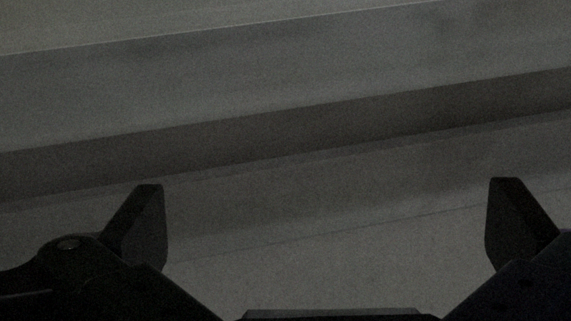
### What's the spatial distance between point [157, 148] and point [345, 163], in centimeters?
Roughly 23cm in a straight line.

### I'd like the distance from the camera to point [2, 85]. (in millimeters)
Depth: 291mm.

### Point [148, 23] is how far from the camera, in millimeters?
About 295mm from the camera.

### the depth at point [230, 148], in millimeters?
Somewhere near 761mm.

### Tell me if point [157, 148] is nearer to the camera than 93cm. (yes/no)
Yes.

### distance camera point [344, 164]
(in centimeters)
About 80cm from the camera.

